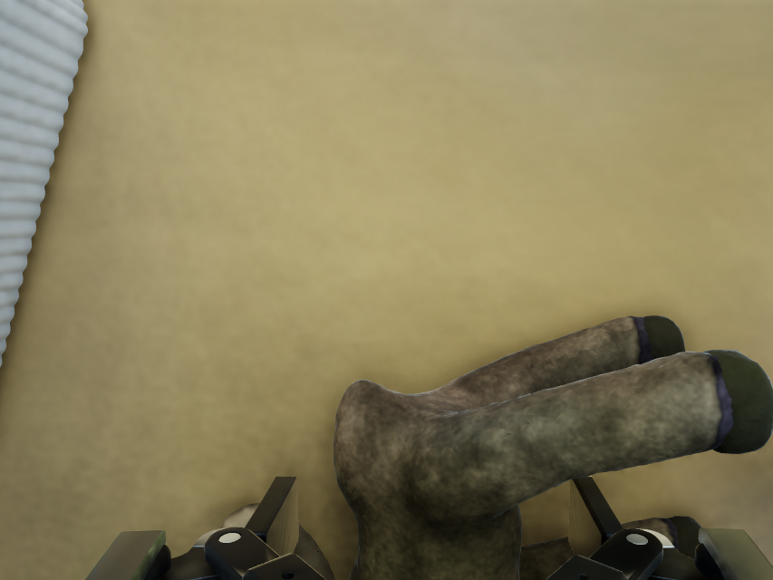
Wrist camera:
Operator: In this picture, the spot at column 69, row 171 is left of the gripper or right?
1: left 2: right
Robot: 1
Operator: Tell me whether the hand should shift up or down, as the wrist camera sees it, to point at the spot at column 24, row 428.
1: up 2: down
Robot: 1
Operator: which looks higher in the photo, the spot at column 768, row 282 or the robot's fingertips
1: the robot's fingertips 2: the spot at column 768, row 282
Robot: 2
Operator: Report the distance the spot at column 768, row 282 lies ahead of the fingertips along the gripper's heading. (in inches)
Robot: 0.3 in
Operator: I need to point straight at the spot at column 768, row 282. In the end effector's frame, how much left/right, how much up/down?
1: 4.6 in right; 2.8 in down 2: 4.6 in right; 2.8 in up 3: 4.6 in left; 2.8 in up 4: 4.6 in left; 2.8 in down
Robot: 2
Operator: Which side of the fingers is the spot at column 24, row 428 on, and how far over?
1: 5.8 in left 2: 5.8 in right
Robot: 1
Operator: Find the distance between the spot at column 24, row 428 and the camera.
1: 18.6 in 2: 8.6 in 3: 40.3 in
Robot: 2
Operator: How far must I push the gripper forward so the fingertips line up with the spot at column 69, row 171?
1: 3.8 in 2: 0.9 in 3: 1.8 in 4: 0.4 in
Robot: 4
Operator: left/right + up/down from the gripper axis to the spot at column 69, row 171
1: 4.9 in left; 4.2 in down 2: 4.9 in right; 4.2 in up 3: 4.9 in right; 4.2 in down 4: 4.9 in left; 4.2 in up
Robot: 4
